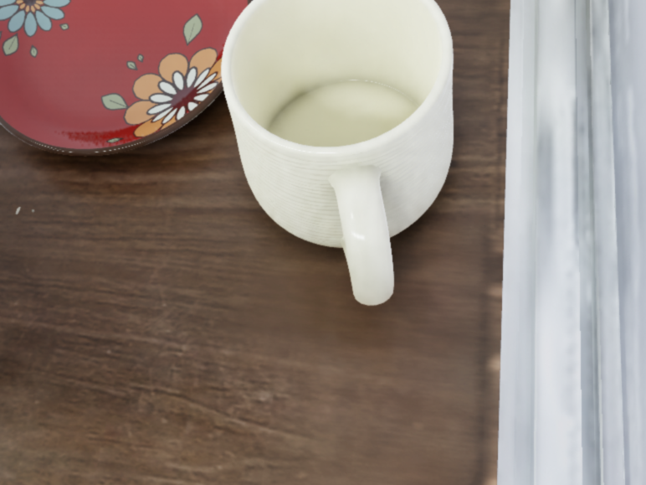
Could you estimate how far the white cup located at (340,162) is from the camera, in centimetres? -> That's 25.1cm.
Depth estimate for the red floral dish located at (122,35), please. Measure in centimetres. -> 38.0cm, roughly.
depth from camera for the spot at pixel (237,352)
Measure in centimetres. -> Looks like 31.0cm.
